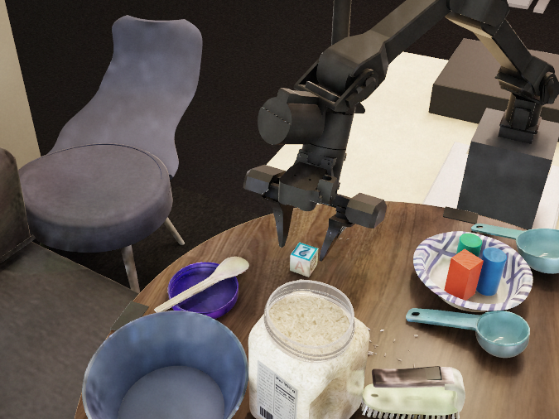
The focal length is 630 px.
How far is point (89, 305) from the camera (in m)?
1.68
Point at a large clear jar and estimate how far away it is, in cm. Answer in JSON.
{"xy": [307, 363], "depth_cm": 59.7}
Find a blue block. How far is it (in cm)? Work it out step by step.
Position in the image: (493, 260)
Opposite edges: (484, 295), (496, 248)
Size in pixels = √((496 − 484)² + (295 − 248)²) = 49 px
True size ≈ 6.6 cm
Depth = focal length × true size / size in pixels = 630 × 6.6 / 49 = 84.9 cm
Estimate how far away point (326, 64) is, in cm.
78.6
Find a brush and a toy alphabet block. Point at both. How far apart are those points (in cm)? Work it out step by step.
Brush: pixel (434, 393), depth ≈ 68.5 cm
Toy alphabet block: pixel (304, 265), depth ≈ 86.1 cm
Offset across the image ≈ 16.8 cm
Depth offset = 86.1 − 68.5 = 17.6 cm
Distance = √(offset across the image² + depth offset²) = √(16.8² + 17.6²) = 24.3 cm
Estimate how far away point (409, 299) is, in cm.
83.3
